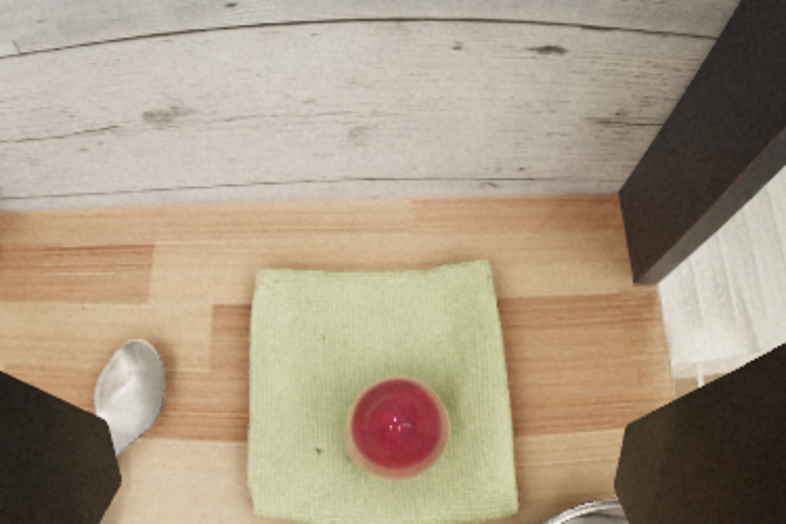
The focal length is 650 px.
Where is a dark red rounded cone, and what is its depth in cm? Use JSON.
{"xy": [416, 428], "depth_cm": 21.3}
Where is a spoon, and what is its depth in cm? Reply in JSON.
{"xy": [143, 380], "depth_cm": 26.2}
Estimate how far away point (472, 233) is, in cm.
29.3
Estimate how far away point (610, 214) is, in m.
0.297
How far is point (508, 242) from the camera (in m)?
0.292
